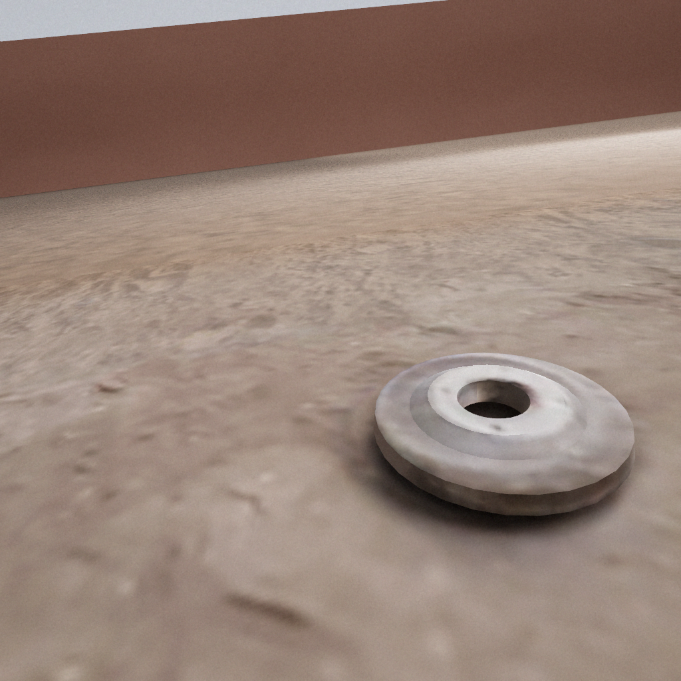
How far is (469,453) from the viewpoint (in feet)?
0.29

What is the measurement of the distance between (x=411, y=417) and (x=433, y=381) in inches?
0.57

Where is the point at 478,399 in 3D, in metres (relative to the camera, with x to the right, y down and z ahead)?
(0.038, 0.016, 0.112)

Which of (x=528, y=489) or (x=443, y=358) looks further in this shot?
(x=443, y=358)

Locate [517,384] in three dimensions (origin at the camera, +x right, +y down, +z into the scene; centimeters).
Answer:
(4.6, 1.1, 10.6)

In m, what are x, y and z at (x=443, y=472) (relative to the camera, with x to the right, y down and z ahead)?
(0.021, 0.027, 0.084)

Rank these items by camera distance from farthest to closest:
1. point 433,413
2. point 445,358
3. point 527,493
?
point 445,358
point 433,413
point 527,493

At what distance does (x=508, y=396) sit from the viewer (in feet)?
0.35

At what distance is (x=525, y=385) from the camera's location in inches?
4.13

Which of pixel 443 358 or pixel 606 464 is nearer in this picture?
pixel 606 464

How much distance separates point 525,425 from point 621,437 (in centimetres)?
1.9

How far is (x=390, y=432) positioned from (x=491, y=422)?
2.3 centimetres

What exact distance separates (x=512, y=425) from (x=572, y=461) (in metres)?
0.01

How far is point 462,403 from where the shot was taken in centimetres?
11.0

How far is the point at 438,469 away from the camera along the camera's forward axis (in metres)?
0.09

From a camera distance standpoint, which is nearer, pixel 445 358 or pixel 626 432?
pixel 626 432

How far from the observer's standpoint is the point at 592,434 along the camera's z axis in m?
0.09

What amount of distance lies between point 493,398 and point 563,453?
2.8 centimetres

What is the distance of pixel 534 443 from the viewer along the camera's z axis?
0.09m

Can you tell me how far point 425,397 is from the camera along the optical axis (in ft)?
0.34

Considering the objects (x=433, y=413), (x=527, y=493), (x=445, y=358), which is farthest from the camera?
(x=445, y=358)

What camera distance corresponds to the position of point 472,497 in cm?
8.0

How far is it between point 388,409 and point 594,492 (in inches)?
1.84
